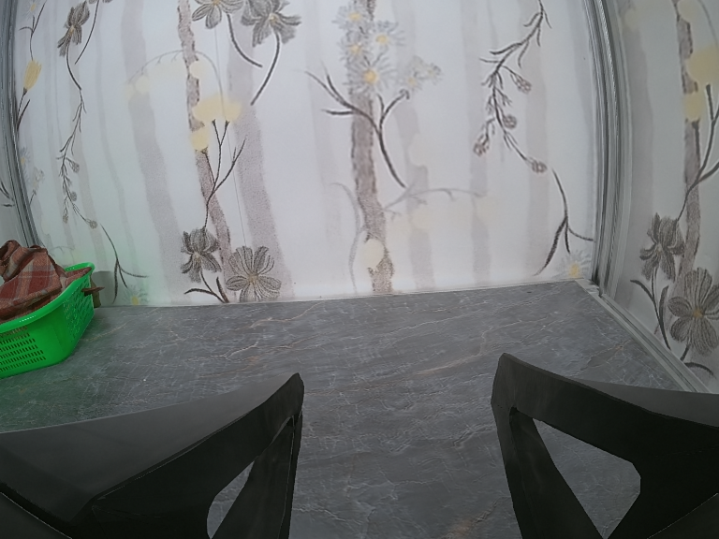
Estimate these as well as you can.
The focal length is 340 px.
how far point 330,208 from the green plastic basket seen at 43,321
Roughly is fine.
Somewhere around 48 cm.
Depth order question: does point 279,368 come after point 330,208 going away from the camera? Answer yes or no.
no
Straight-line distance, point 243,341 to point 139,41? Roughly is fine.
They're about 55 cm apart.
